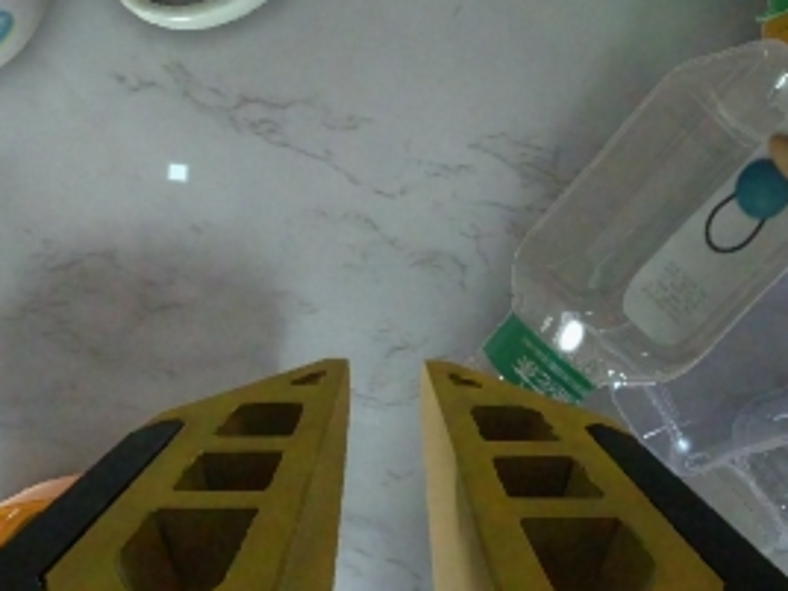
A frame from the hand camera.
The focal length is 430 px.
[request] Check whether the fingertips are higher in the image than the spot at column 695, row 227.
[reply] No
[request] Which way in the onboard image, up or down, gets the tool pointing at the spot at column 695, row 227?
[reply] Up
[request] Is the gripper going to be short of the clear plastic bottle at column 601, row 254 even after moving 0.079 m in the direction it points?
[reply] No
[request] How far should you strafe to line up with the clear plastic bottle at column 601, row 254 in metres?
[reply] 0.065 m right
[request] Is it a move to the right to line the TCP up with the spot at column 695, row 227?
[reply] Yes
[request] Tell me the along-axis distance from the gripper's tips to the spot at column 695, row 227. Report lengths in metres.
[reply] 0.041 m
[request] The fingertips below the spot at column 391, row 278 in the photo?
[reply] Yes
